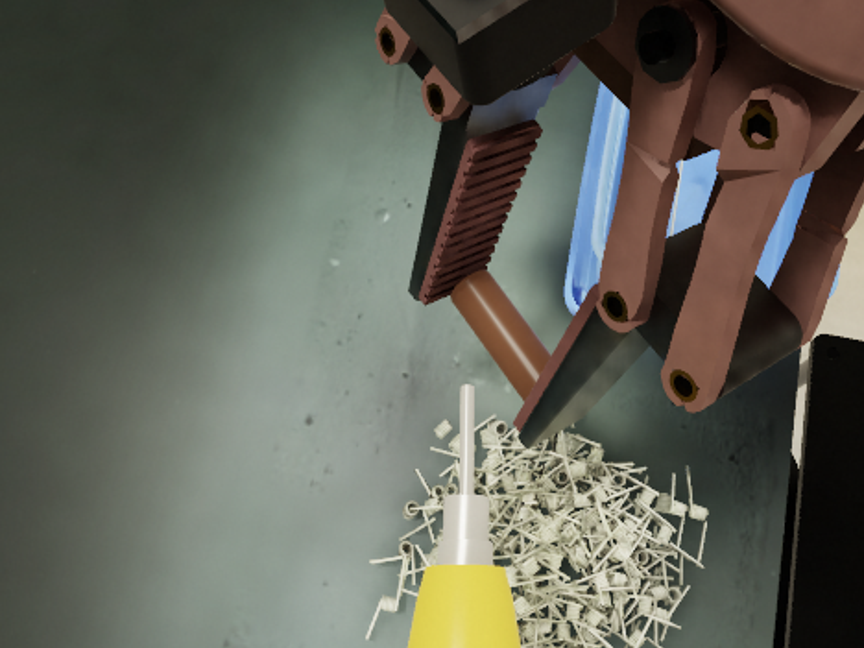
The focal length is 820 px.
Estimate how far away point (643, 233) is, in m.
0.134
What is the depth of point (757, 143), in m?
0.110
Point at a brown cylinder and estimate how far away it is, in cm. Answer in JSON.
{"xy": [495, 329], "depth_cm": 21.3}
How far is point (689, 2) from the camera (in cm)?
11.3
